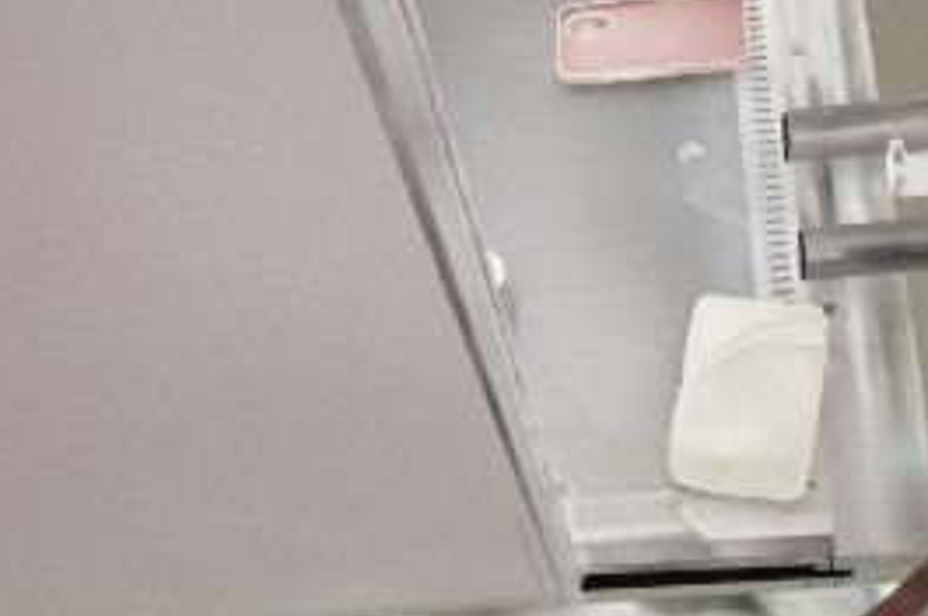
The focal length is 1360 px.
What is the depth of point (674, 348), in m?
1.06
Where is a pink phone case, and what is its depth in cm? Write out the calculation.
Position in the image: (667, 36)
Edges: (557, 46), (749, 26)
Apparent size = √((749 − 557)² + (46 − 26)²) = 193 px
Physical size ≈ 16.5 cm
Depth = focal length × physical size / apparent size = 1360 × 16.5 / 193 = 116.3 cm
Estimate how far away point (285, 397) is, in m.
0.70
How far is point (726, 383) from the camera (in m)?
0.96
